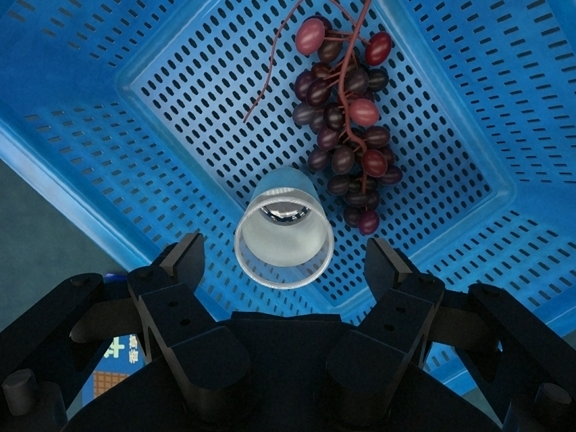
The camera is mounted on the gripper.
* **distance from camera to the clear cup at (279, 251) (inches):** 8
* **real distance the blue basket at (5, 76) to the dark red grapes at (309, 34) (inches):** 7
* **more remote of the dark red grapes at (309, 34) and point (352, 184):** point (352, 184)
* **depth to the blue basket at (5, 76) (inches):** 6
